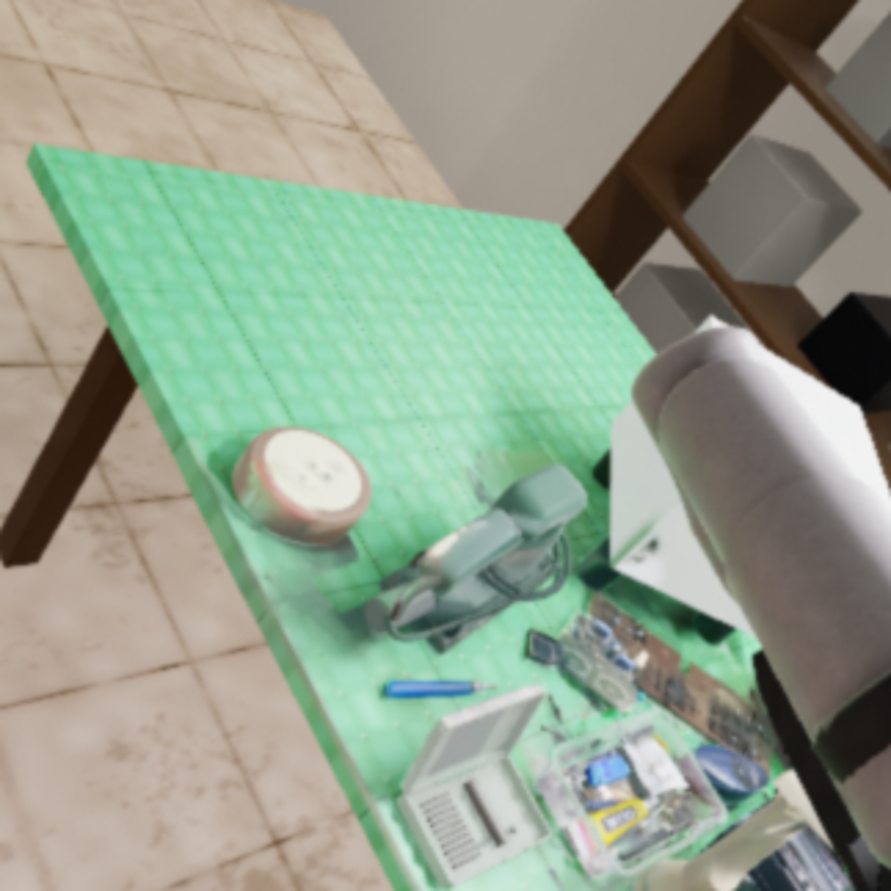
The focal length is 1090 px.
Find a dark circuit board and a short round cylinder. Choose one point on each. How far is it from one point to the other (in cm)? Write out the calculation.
Dark circuit board: pixel (580, 635), depth ≈ 112.0 cm
Short round cylinder: pixel (296, 478), depth ≈ 98.6 cm
Difference in the image plane ≈ 30.8 cm
Depth difference = 112.0 - 98.6 = 13.4 cm
Distance = √(difference in the image plane² + depth difference²) = √(30.8² + 13.4²) = 33.6 cm
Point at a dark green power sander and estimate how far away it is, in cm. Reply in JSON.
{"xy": [459, 575], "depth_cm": 90.8}
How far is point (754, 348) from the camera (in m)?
0.674
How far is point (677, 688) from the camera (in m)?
1.151
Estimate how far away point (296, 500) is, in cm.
97.1
